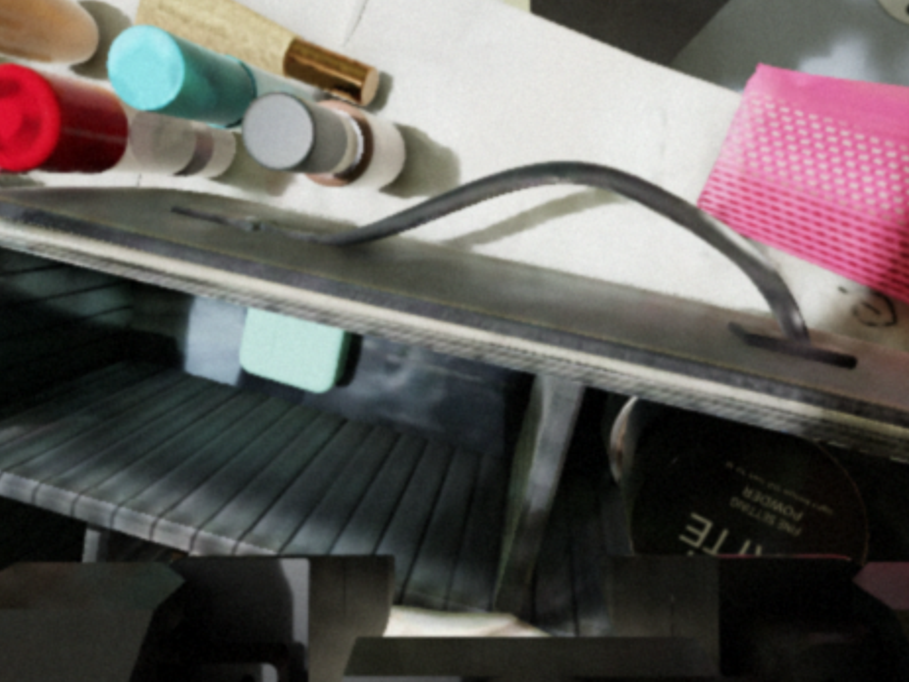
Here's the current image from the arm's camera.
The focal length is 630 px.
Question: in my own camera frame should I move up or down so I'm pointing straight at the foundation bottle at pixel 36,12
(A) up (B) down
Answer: A

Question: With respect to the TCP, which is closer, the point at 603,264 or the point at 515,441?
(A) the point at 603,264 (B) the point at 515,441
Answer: B

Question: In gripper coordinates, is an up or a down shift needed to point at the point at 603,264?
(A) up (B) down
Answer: A

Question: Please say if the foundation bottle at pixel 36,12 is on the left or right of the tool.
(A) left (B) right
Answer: A

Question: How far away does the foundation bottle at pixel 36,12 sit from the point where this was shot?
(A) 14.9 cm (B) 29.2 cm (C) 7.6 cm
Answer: B

